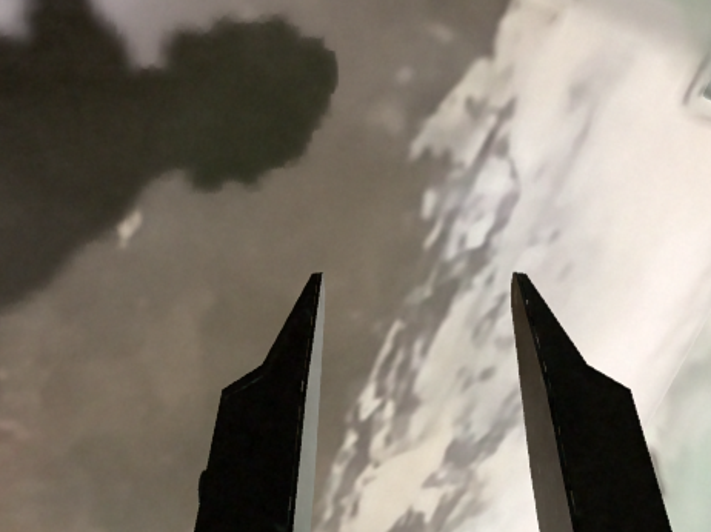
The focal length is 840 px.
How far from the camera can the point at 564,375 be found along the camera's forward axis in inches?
4.76

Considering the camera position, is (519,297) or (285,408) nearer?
(285,408)

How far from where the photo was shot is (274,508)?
105 millimetres

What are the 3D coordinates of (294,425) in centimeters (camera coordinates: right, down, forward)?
(-0.8, 2.1, 11.5)

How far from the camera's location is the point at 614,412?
0.115m

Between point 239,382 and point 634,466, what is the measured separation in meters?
0.055

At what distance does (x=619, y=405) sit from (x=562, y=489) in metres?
0.016

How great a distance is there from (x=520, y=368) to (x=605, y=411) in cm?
2.7

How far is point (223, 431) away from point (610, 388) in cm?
5.4

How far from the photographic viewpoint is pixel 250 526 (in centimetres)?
10.4

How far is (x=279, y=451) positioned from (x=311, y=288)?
3.8 cm

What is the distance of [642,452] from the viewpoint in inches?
4.32

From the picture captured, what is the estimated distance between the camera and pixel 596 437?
0.367ft

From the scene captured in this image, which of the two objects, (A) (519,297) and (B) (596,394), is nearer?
(B) (596,394)

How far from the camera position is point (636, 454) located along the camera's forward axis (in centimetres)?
11.0

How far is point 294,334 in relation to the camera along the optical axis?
0.431ft

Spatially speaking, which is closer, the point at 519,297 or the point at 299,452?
the point at 299,452

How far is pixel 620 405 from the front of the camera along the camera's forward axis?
0.380 feet

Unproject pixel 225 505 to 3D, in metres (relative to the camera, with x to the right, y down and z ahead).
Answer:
(-0.016, 0.029, 0.106)

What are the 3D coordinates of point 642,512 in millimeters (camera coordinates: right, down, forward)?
(35, 30, 103)
